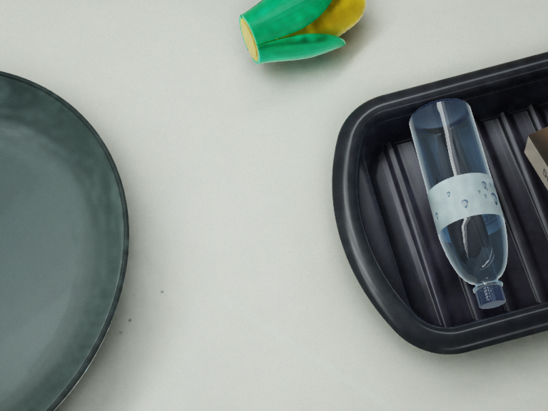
How far does the camera sit from the toy water bottle at x=464, y=245? A rough figure will do.
roughly 44cm
Which is more close to camera, pixel x=138, y=23 or pixel x=21, y=320?
pixel x=21, y=320
Tell me by how much pixel x=70, y=46 is farther from the camera than pixel x=513, y=367. A rough figure will do.
roughly 12cm
Range to pixel x=8, y=270? A rough figure will do.
roughly 50cm
From this vantage point, how far off is pixel x=197, y=340? A rough figure will do.
roughly 47cm
I want to know how far pixel x=71, y=331 is from the camera. A rough figure will do.
roughly 47cm
Pixel x=71, y=331 from the toy water bottle at x=464, y=245, distance? A rough figure will do.
roughly 22cm
